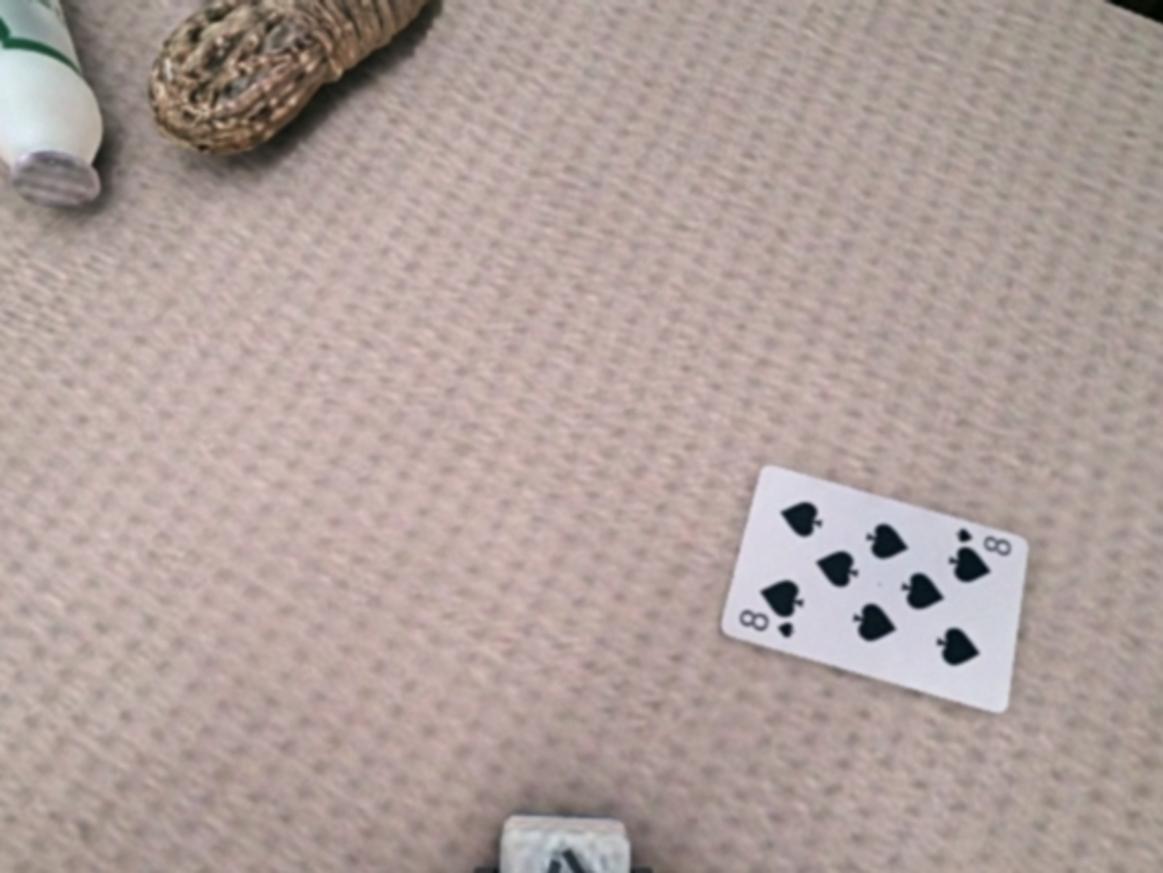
- How much is the width of the playing card at column 938, row 646?
- approx. 2.2 inches
- How far off is the playing card at column 938, row 646 from whoever took this picture?
- approx. 8.2 inches
- Figure out the length of the playing card at column 938, row 646.
- approx. 3.4 inches
